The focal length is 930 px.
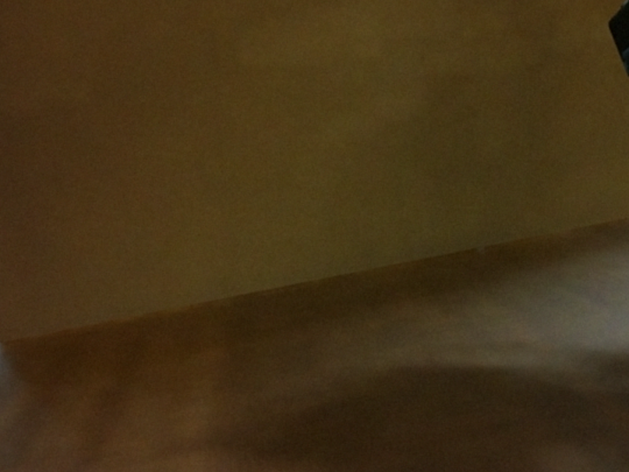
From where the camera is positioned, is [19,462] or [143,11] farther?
[143,11]

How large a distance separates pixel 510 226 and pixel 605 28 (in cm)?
15.0

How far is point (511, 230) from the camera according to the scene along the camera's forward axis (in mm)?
634

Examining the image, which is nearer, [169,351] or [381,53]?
[169,351]

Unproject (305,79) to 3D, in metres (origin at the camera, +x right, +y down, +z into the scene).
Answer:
(-0.005, -0.101, 0.604)

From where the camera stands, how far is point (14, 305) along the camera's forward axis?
61.6 cm

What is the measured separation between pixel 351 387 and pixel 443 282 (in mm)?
178

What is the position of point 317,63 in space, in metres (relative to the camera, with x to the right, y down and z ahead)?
(0.002, -0.112, 0.603)

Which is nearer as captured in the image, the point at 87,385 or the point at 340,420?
the point at 340,420

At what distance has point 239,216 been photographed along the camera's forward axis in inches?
24.28

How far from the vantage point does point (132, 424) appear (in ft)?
1.281

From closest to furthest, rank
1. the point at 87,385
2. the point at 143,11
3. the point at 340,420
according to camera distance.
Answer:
the point at 340,420, the point at 87,385, the point at 143,11

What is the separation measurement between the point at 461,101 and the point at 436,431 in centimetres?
34.4

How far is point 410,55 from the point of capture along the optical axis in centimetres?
60.7

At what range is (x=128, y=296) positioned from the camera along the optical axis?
0.621m

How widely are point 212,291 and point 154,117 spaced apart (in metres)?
0.120

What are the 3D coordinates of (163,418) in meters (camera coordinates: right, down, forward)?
(-0.061, 0.074, 0.390)

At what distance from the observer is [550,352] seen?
373mm

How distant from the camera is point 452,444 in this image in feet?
0.984

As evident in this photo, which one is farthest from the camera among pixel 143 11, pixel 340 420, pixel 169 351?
pixel 143 11

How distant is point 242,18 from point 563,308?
0.286 meters

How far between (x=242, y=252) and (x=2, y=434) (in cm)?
23.6

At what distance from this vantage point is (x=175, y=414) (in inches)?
15.46
